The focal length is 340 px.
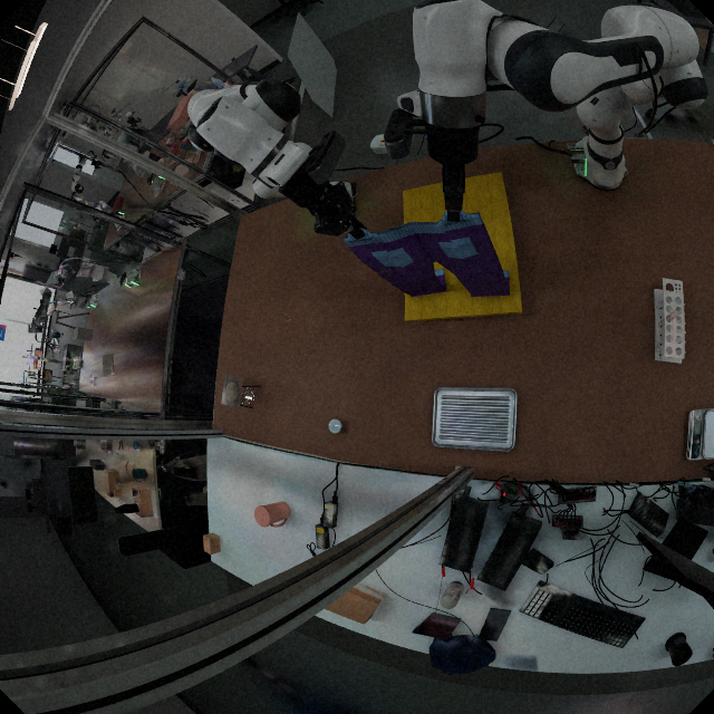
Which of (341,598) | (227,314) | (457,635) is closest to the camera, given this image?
(457,635)

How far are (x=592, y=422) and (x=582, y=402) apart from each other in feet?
0.218

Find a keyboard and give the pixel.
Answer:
(598, 628)

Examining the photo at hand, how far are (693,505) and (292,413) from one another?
142.7 cm

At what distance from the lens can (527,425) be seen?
0.875 m

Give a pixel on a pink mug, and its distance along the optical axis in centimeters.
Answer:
[276, 511], 117.1 centimeters

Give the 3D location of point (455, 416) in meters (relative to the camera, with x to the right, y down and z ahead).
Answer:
(0.301, 0.182, 0.984)

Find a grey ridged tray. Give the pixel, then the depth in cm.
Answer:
[472, 406], 96.3 cm

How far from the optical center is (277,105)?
0.455m

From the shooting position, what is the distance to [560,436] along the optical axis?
0.820 m

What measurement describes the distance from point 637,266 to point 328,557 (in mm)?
1098

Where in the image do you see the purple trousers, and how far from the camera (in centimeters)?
(466,251), 63.6 centimeters

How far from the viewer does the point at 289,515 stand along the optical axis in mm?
1237

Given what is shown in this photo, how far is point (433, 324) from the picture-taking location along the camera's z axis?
1065 millimetres

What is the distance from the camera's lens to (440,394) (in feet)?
3.343

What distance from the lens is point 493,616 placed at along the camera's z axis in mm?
794

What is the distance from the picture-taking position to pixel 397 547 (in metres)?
0.425

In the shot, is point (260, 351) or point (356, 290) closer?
point (356, 290)

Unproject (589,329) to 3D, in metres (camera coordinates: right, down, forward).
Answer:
(0.677, -0.080, 0.814)

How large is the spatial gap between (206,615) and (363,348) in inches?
40.66

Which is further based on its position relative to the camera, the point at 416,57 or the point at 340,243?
the point at 340,243

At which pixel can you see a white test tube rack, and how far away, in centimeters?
(671,333), 61.6 centimeters
